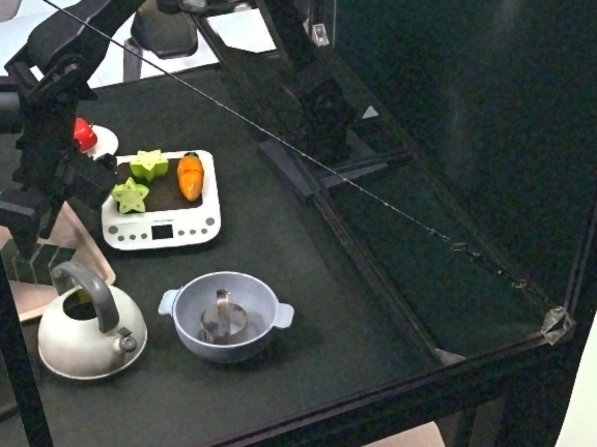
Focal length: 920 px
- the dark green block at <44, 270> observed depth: 113 cm
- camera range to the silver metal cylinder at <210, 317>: 109 cm
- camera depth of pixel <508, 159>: 112 cm
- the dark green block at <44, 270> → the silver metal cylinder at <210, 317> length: 22 cm
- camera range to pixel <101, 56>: 102 cm
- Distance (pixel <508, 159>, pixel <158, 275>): 46 cm
